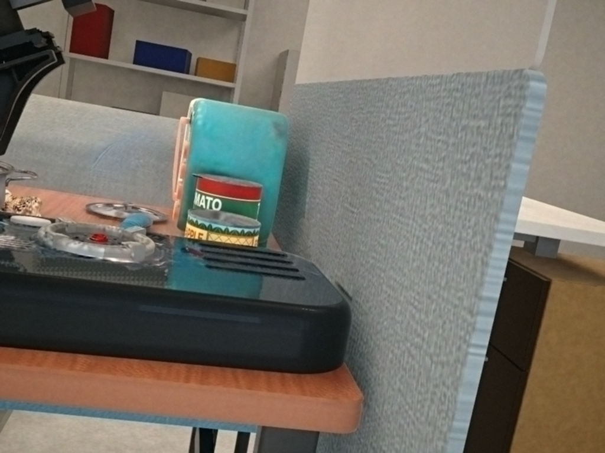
> Distance of the dark stove seen at (98,275) from the lens? Use mm. Tell me briefly.
The dark stove seen at (98,275) is at a depth of 417 millimeters.
> Distance of point (501,187) from the lens? Use mm. Tell me briefly.
Point (501,187) is at a depth of 311 millimeters.
> Distance of the cooking pot seen at (5,172) from the lens? Use mm. Tell me briefly.
The cooking pot seen at (5,172) is at a depth of 471 millimeters.
